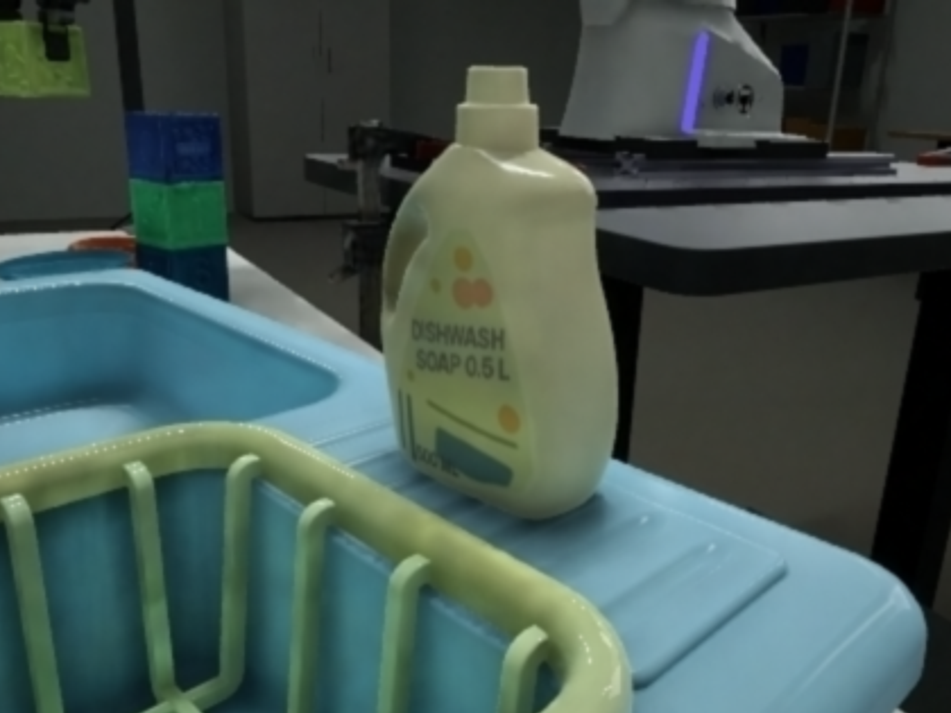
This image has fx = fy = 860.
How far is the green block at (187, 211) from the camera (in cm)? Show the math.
Actual size ≈ 7.5 cm
Endpoints: (134, 216), (226, 209)
Size in the image = sqrt((226 - 134)^2 + (216 - 209)^2) = 92 px
Distance = focal length * actual size / size in the image = 860 * 7.5 / 92 = 70.1 cm
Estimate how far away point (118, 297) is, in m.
0.39
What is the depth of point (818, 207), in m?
0.65
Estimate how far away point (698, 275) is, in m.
0.44
